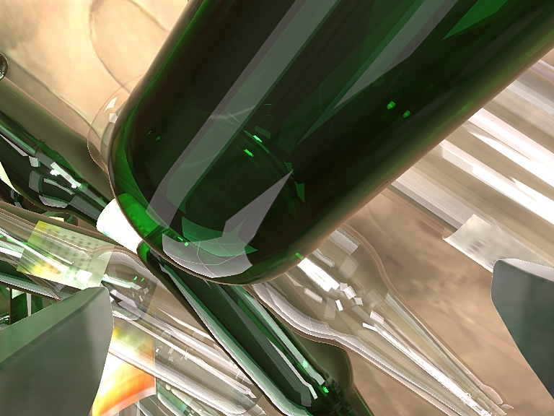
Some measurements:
Please give distance of the point at (12, 20) from the point at (68, 334). Measure in meters. Just the number.
Answer: 0.346
How far back from the lens is the point at (128, 43)? Measure in meters. Just the number.
Answer: 0.289
Is the camera more than 0.2m away from the point at (12, 20)?
Answer: Yes.
Find the depth of the point at (68, 334). Measure in meters. Just the number.
Answer: 0.084
How much distance lies between the point at (59, 318) and the point at (489, 235), point to point? Measure in meters. Just the number.
Answer: 0.116
